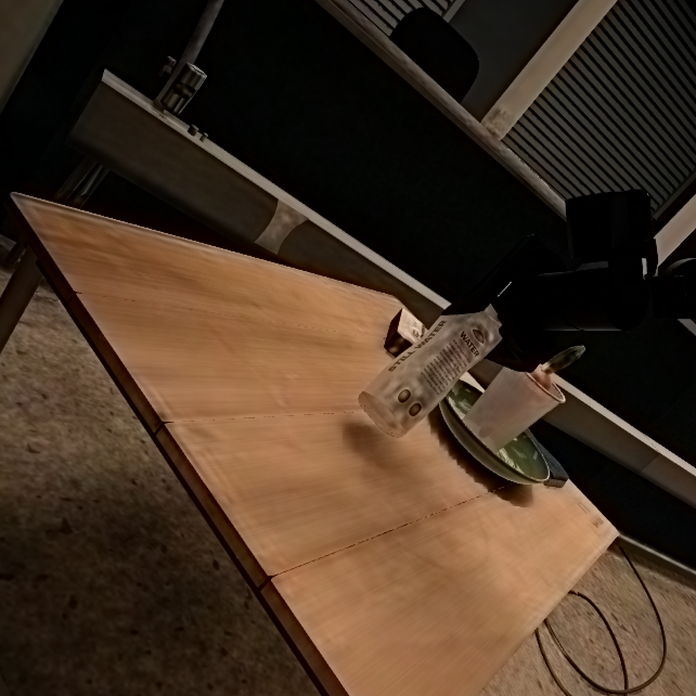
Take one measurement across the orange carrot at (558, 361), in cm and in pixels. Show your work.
Real size ≈ 6.7 cm
Edge pixels: (538, 382), (574, 347)
Size in the image = √((574 − 538)² + (382 − 347)²) = 50 px
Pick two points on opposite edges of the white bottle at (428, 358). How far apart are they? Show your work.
Real size ≈ 6.1 cm
Edge pixels: (414, 344), (454, 384)
Size in the image = √((454 − 414)² + (384 − 344)²) = 57 px
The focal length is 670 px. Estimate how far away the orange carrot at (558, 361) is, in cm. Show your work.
Depth = focal length × real size ÷ size in the image = 670 × 6.7 ÷ 50 = 89.8 cm
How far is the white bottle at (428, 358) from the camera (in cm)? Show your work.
Depth = focal length × real size ÷ size in the image = 670 × 6.1 ÷ 57 = 71.7 cm
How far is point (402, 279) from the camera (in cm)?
155.3
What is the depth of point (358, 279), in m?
1.50
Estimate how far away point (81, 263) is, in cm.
61.4
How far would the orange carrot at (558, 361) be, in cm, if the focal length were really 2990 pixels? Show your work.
Depth = focal length × real size ÷ size in the image = 2990 × 6.7 ÷ 50 = 400.7 cm
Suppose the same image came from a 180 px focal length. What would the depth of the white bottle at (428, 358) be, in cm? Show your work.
Depth = focal length × real size ÷ size in the image = 180 × 6.1 ÷ 57 = 19.3 cm
